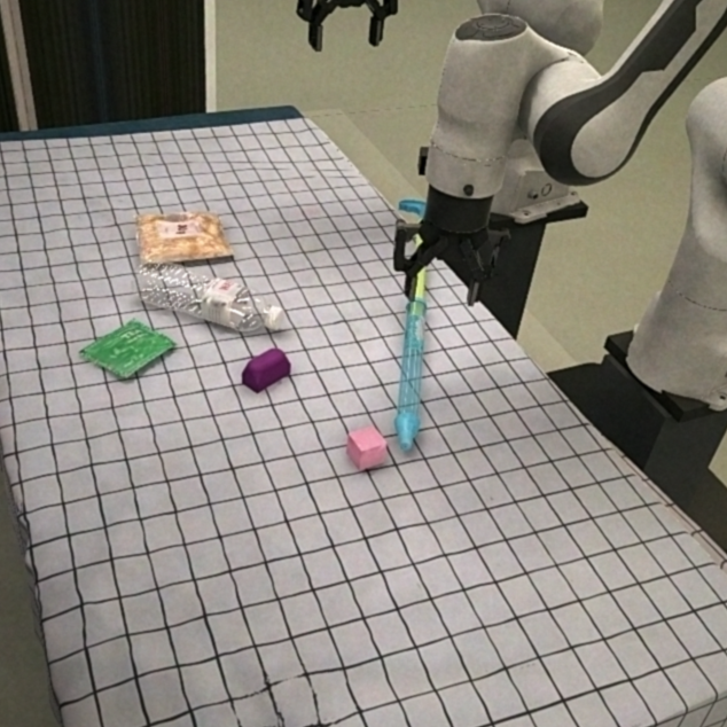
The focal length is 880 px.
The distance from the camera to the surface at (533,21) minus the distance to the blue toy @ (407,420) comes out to 22.2 centimetres.
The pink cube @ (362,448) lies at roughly 103.1 centimetres from the camera.
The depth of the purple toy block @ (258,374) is 112.4 centimetres.
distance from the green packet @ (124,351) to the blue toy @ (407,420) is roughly 38.9 centimetres
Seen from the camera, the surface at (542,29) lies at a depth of 129.2 centimetres.
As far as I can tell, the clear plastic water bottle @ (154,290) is 123.2 centimetres from the camera.
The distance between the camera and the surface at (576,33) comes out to 127.8 centimetres.
